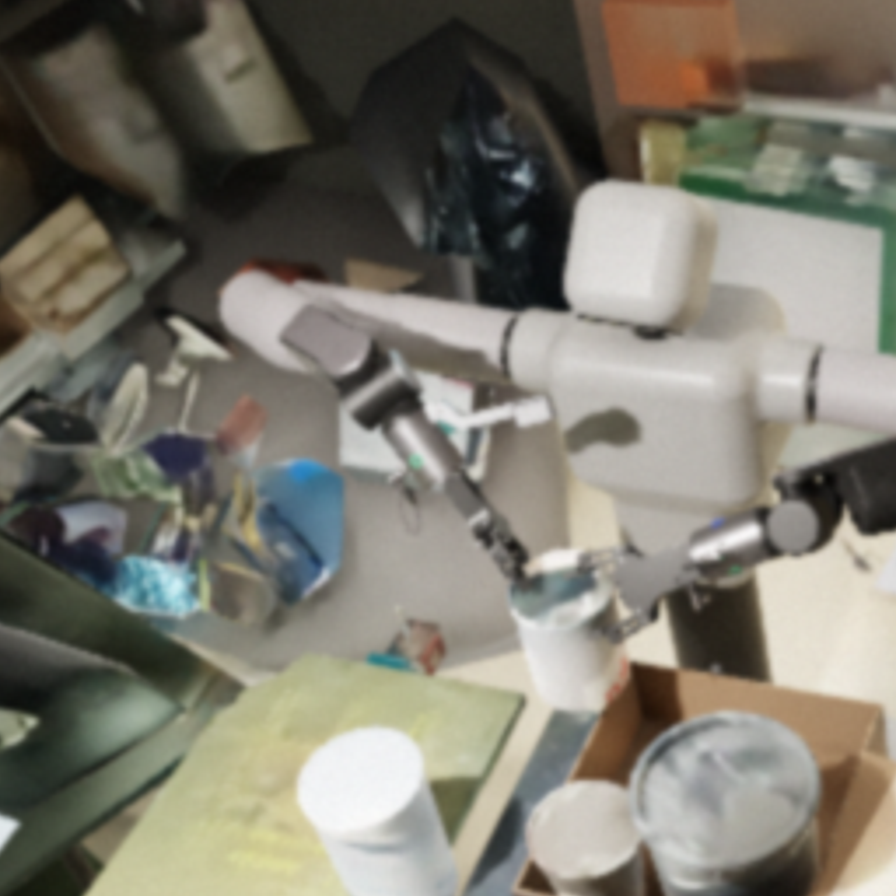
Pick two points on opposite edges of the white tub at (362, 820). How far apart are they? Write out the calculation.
Physical size ≈ 12.4 cm
Edge pixels: (326, 850), (437, 813)
Size in pixels = √((437 − 326)² + (850 − 813)²) = 117 px
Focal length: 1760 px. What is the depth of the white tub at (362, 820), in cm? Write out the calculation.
Distance = focal length × physical size / size in pixels = 1760 × 12.4 / 117 = 186.5 cm
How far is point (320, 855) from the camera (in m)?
2.059
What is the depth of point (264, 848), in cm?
208.1
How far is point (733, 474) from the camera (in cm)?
205.8
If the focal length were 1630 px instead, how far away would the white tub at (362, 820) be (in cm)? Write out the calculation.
Distance = focal length × physical size / size in pixels = 1630 × 12.4 / 117 = 172.8 cm
